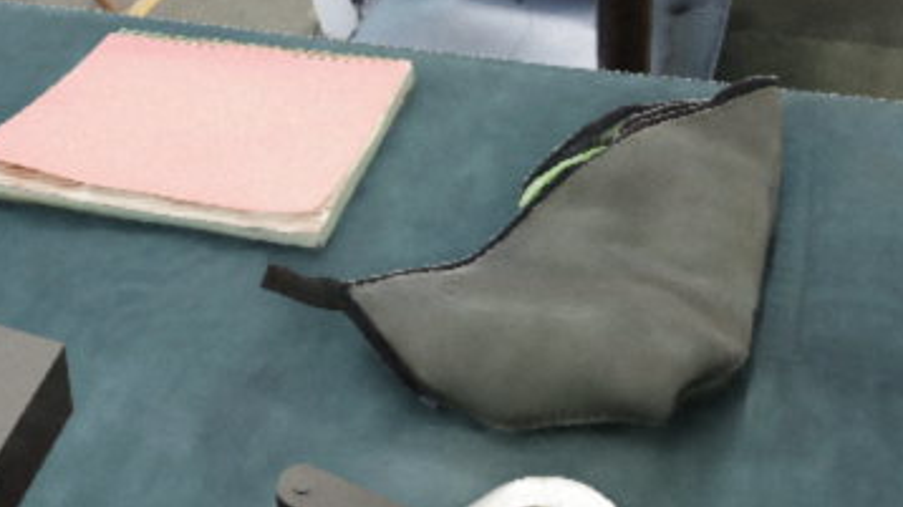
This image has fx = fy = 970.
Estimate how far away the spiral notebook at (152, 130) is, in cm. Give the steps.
Actual size ≈ 21.4 cm
Edge pixels: (17, 116), (373, 155)
Size in pixels = √((373 − 17)² + (155 − 116)²) = 358 px
Distance = focal length × actual size / size in pixels = 970 × 21.4 / 358 = 58.0 cm
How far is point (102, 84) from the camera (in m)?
0.595
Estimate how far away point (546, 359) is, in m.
0.412
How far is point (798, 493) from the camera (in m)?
0.398
